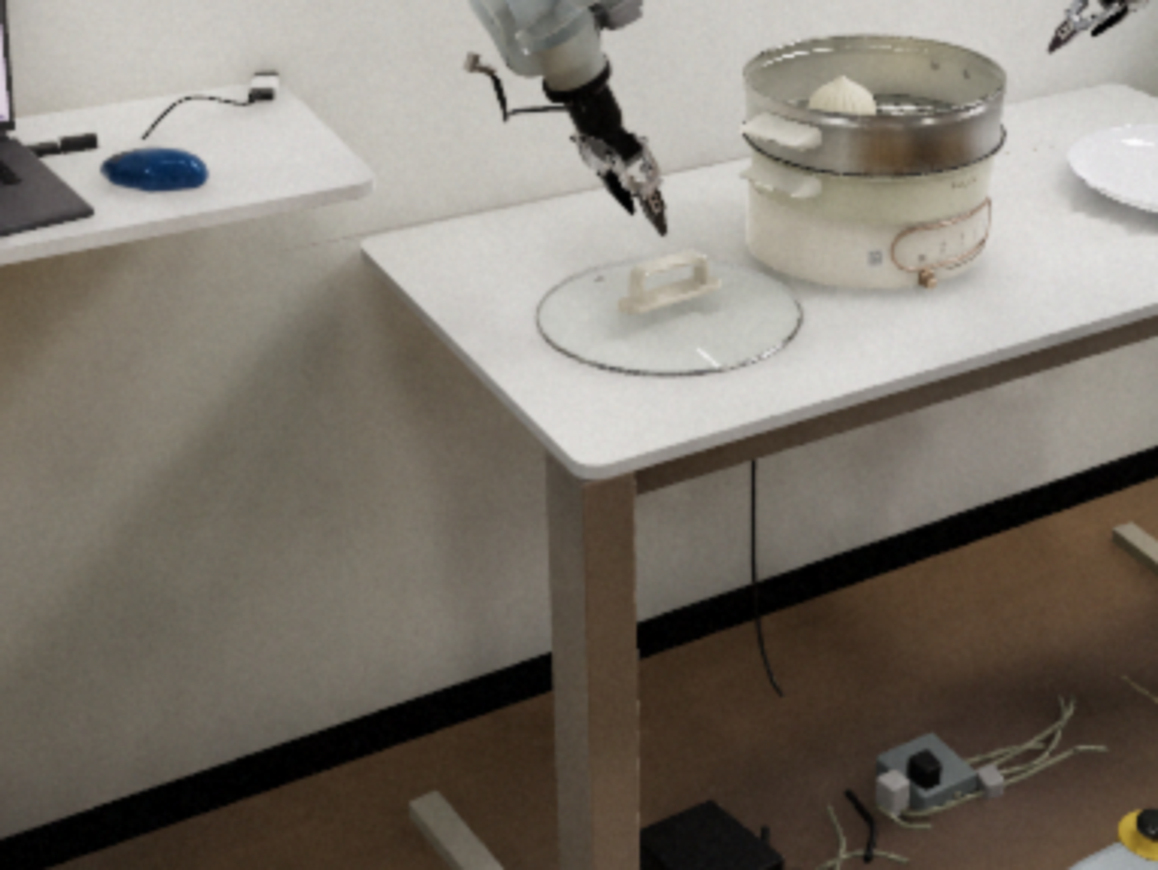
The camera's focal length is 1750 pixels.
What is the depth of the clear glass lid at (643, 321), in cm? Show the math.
Actual span ≈ 28.1 cm
Opposite edges: (542, 339), (793, 295)
Apparent span = sqrt((793 - 542)^2 + (339 - 295)^2) = 255 px
Depth = focal length * actual span / apparent span = 1750 * 28.1 / 255 = 192.8 cm
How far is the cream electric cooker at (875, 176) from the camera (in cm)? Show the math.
Actual span ≈ 27.5 cm
Opposite edges: (749, 181), (993, 172)
Apparent span = sqrt((993 - 749)^2 + (181 - 172)^2) = 244 px
Depth = focal length * actual span / apparent span = 1750 * 27.5 / 244 = 197.2 cm
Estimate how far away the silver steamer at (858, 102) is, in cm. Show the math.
Actual span ≈ 28.2 cm
Opposite edges: (746, 92), (1003, 116)
Apparent span = sqrt((1003 - 746)^2 + (116 - 92)^2) = 258 px
Depth = focal length * actual span / apparent span = 1750 * 28.2 / 258 = 191.3 cm
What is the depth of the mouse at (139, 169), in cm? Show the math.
Actual span ≈ 10.3 cm
Opposite edges: (100, 169), (209, 169)
Apparent span = 209 - 100 = 109 px
Depth = focal length * actual span / apparent span = 1750 * 10.3 / 109 = 165.4 cm
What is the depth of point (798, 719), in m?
2.383
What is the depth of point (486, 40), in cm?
204.8
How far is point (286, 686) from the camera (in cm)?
221.3
